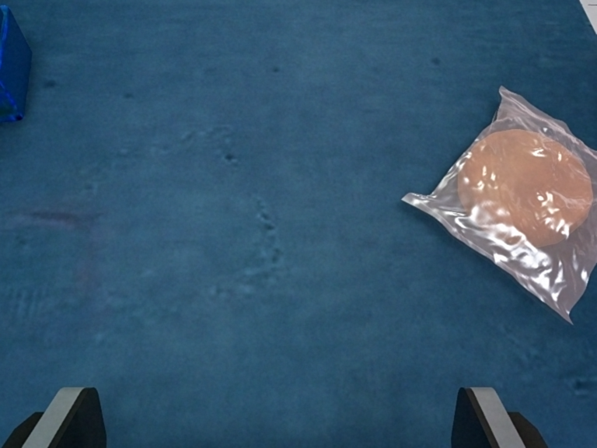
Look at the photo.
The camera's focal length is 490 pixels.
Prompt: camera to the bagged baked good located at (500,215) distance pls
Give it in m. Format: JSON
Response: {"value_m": 0.264}

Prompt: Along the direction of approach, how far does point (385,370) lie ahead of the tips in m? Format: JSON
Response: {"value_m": 0.101}

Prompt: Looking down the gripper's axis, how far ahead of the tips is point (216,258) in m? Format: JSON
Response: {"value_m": 0.145}

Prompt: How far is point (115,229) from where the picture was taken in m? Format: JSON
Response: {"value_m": 0.276}

